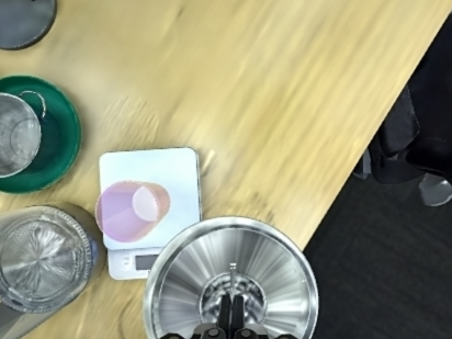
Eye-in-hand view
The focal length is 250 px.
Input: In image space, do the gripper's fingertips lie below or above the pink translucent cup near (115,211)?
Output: Below
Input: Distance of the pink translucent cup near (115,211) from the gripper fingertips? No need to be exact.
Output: About 9 in
